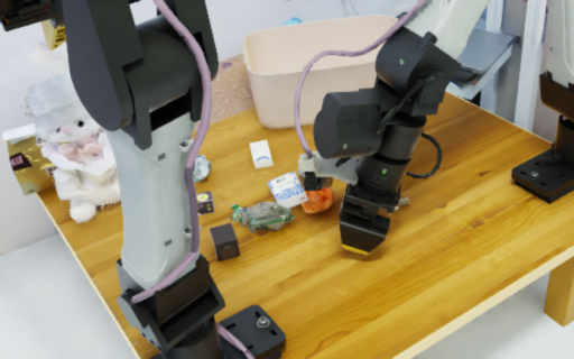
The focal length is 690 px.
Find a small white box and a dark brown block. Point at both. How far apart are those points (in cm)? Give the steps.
Small white box: at (259, 153), depth ≈ 109.7 cm
Dark brown block: at (222, 247), depth ≈ 90.1 cm
Offset in the image plane ≈ 13.7 cm
Depth offset = 109.7 - 90.1 = 19.6 cm
Straight-line distance = sqrt(offset in the image plane^2 + depth offset^2) = sqrt(13.7^2 + 19.6^2) = 23.9 cm
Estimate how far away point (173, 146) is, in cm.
54.6
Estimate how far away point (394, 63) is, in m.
0.77
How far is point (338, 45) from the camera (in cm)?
128.7
